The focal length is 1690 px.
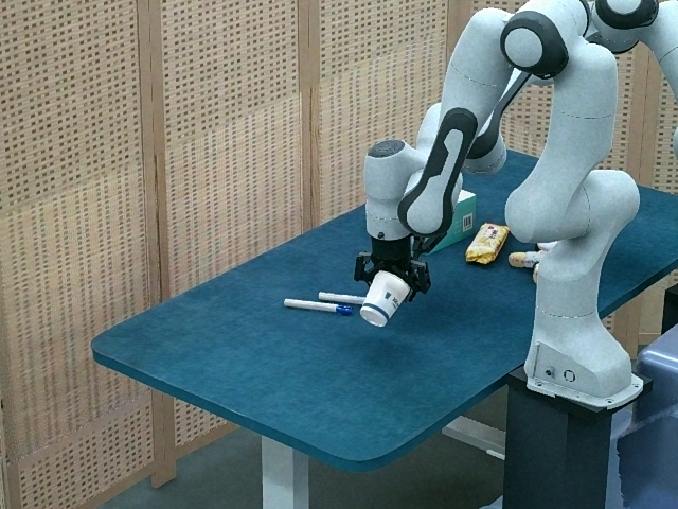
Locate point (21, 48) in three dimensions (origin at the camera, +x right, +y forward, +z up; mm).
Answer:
(-640, 3409, 415)

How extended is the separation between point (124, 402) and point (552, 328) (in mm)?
1285

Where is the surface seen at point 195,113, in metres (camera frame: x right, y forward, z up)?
(-0.328, 3.868, 0.321)

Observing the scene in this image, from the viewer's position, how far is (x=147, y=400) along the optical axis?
13.179 ft

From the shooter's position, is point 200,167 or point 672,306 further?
point 200,167

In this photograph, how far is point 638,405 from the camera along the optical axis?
3.22 m

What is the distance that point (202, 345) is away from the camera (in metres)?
3.26

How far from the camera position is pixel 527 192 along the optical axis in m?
2.93

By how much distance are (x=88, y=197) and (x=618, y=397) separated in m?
1.29

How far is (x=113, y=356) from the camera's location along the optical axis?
321.8 centimetres

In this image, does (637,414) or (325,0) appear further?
(325,0)

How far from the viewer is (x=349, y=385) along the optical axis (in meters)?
3.12

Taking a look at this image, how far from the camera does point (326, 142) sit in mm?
4222

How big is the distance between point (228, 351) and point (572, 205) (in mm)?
743

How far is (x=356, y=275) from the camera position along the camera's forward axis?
3261 millimetres

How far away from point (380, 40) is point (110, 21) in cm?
87.2

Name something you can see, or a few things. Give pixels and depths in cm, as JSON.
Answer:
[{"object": "white paper cup", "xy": [377, 303], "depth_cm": 319.4}, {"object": "white marker", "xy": [304, 303], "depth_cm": 339.7}, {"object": "yellow snack packet", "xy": [491, 248], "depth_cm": 360.2}]

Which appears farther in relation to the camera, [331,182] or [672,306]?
[331,182]
